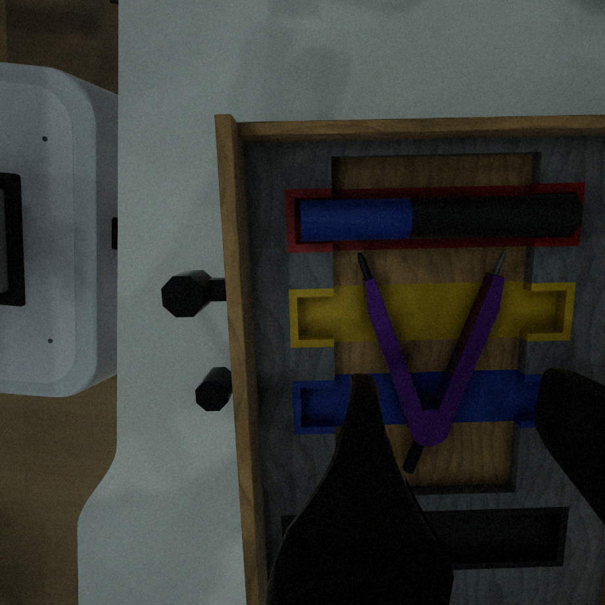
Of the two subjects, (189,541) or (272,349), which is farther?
(189,541)

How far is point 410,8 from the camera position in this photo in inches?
7.66

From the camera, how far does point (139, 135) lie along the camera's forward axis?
21.0cm

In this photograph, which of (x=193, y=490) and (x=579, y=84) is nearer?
(x=579, y=84)

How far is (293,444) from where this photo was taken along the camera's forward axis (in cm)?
15.5

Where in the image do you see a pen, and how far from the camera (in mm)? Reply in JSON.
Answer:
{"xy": [479, 216], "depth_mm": 127}

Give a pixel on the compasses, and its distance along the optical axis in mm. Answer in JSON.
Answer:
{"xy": [434, 422], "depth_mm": 150}

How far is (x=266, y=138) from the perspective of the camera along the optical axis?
0.126 m

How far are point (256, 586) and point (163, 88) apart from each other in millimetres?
234

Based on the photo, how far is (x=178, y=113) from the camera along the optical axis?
0.681ft

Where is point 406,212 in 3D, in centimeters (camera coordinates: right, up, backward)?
(3.5, 3.0, -12.8)

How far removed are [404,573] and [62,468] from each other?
1.318 meters

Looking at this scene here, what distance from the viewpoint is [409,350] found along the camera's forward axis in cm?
15.2

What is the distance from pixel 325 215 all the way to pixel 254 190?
2.7 cm

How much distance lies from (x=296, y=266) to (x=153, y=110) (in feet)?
0.450

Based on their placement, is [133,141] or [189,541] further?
[189,541]

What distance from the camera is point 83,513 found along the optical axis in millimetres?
259

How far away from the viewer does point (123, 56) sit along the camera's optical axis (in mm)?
203

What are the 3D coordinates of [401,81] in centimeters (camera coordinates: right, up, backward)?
(5.3, 11.9, -20.2)
